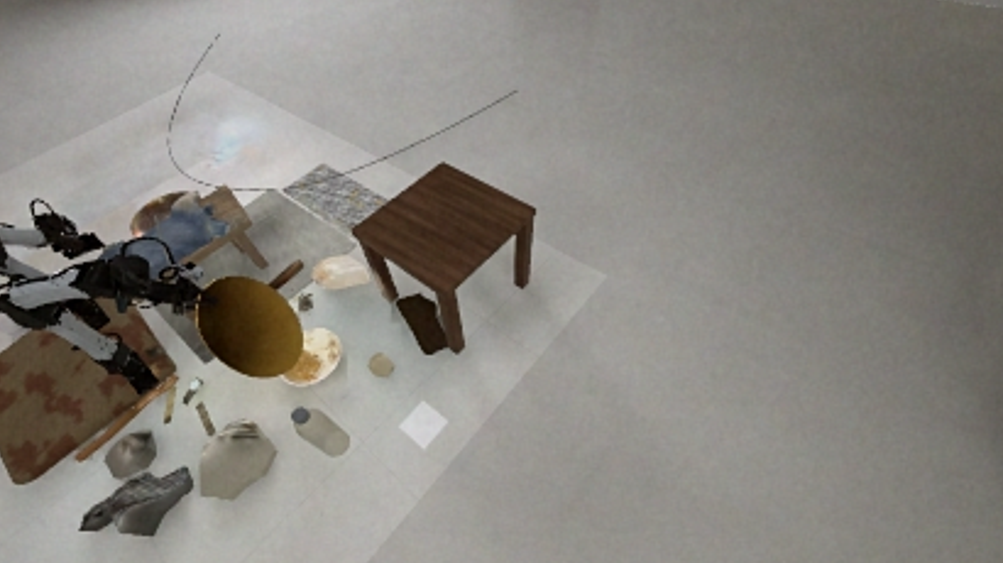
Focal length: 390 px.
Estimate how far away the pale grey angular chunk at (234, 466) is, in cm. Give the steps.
Actual size ~ 18.7 cm
Endpoints: (212, 438), (249, 484)
Size in pixels = sqrt((249 - 212)**2 + (484 - 438)**2) = 59 px
Distance from the camera = focal length * actual size / size in pixels = 390 * 18.7 / 59 = 123.6 cm
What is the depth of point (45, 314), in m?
1.042
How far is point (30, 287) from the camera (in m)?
0.969
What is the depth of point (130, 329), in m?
1.491
